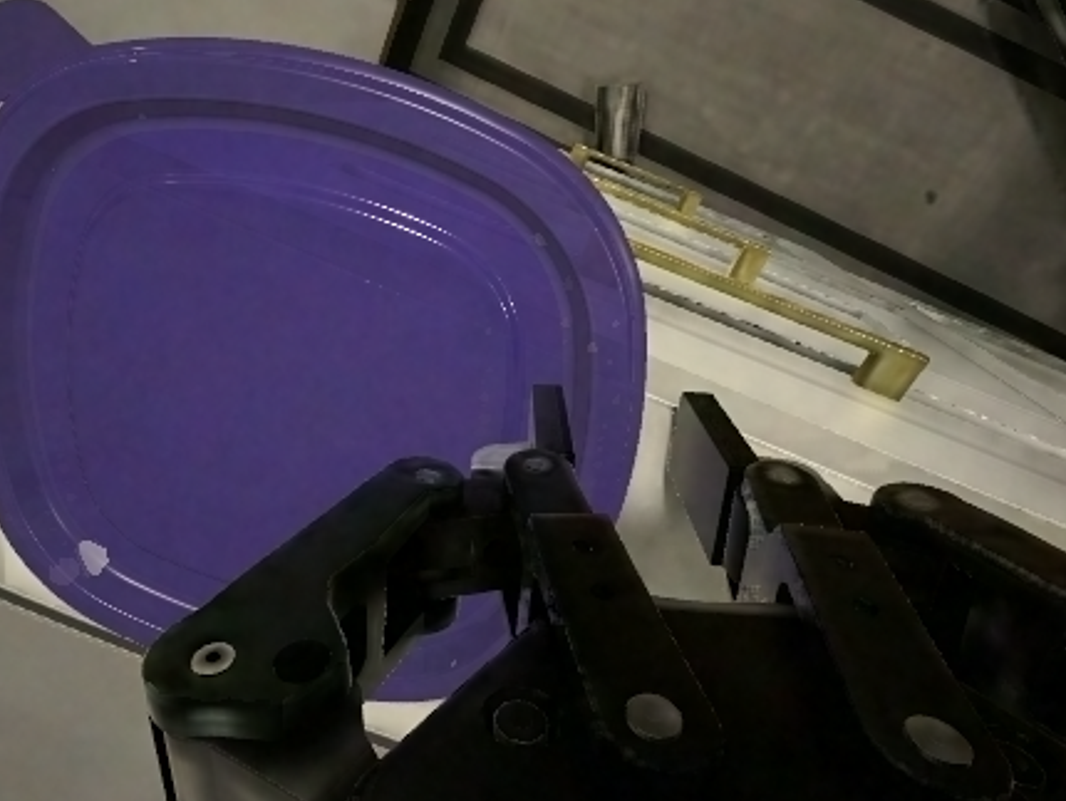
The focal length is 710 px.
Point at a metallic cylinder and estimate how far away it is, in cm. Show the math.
Pixel: (621, 120)
Edge pixels: (594, 122), (642, 122)
Span in the image = 642 − 594 = 48 px
Real span ≈ 6.3 cm
Distance from the camera = focal length × real span ÷ span in the image = 710 × 6.3 ÷ 48 = 93.2 cm
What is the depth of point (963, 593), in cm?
11.1
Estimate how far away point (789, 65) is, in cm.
96.0
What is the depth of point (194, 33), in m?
0.447
